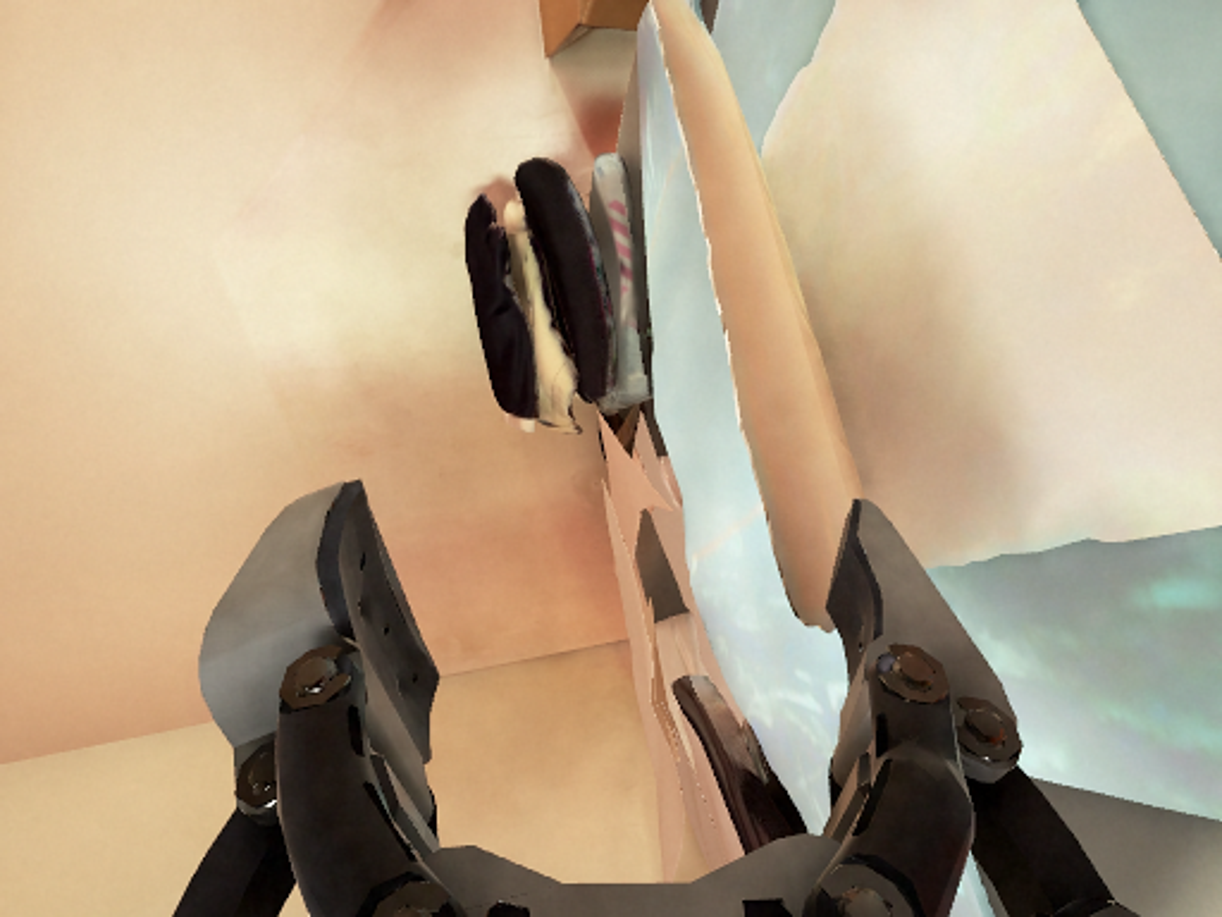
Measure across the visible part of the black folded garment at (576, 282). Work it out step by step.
Physical size ≈ 21.9 cm
Endpoints: (540, 158), (610, 393)
Size in pixels = √((610 − 540)² + (393 − 158)²) = 245 px
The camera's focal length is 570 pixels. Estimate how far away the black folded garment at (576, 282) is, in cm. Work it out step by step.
Depth = focal length × physical size / size in pixels = 570 × 21.9 / 245 = 51.0 cm
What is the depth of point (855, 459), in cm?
25.6
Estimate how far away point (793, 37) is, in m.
0.264
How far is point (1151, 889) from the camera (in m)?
0.164
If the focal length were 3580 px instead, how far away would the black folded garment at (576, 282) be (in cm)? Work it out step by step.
Depth = focal length × physical size / size in pixels = 3580 × 21.9 / 245 = 320.0 cm
